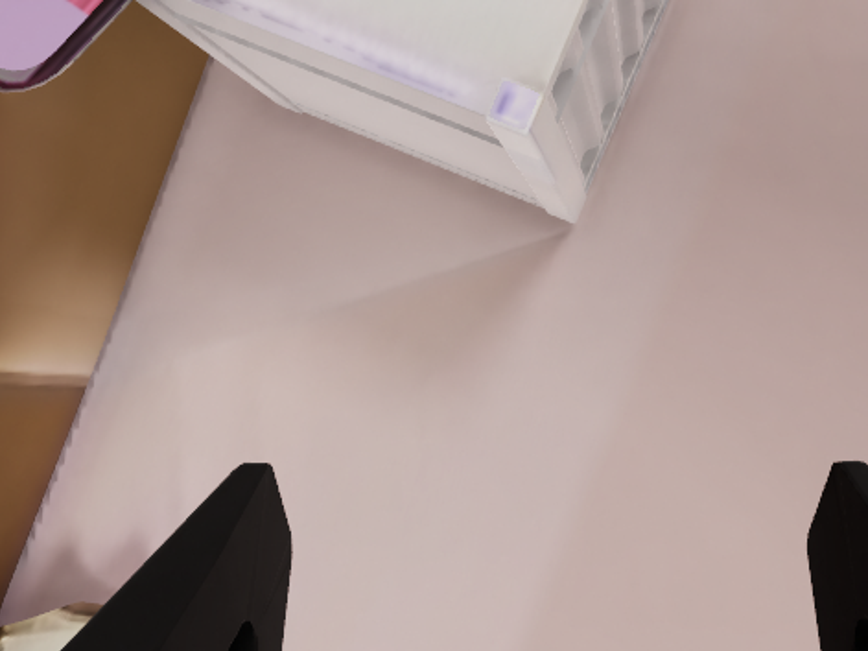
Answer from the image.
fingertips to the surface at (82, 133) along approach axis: 15 centimeters
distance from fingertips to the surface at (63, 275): 20 centimeters
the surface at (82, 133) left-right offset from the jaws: Left: 12 centimeters
